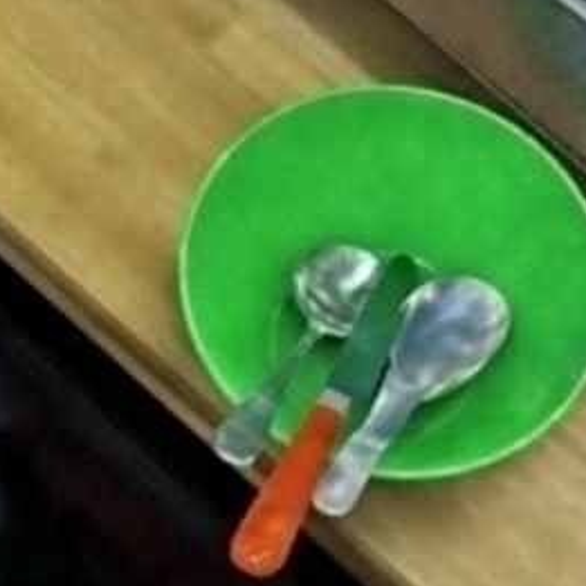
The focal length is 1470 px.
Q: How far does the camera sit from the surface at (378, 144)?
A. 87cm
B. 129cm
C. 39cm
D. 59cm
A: D. 59cm
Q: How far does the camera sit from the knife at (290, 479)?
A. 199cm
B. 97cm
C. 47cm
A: C. 47cm
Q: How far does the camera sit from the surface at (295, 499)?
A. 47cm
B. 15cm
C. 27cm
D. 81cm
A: A. 47cm
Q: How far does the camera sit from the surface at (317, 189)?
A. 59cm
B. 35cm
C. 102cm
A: A. 59cm
